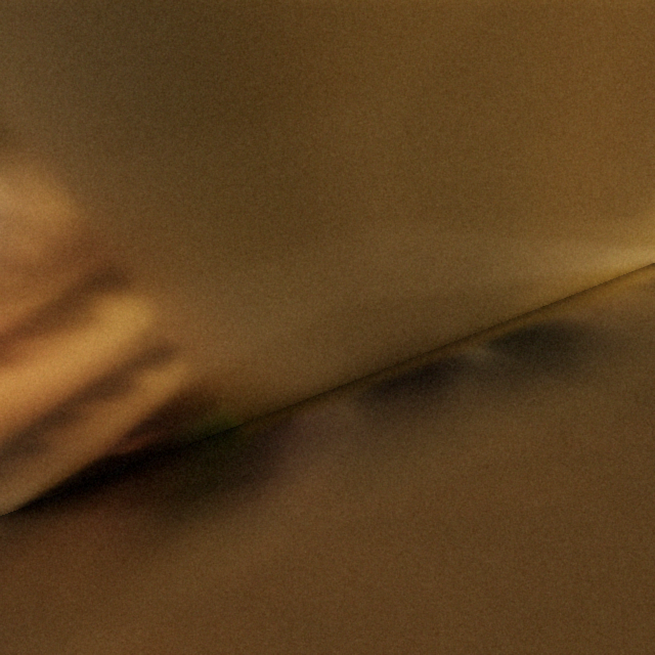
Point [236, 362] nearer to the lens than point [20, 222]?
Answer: No
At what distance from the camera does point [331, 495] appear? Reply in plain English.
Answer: Point [331, 495] lies at roughly 11.4 centimeters from the camera.
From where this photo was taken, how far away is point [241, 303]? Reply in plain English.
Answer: The depth of point [241, 303] is 12.0 centimeters.
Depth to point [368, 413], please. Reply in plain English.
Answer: The camera depth at point [368, 413] is 14.7 centimeters.
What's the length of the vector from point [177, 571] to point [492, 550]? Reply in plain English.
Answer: From point [177, 571] to point [492, 550] it is 14.1 centimeters.
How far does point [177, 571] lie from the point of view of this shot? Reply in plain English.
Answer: The range from the camera to point [177, 571] is 10.3 centimeters.
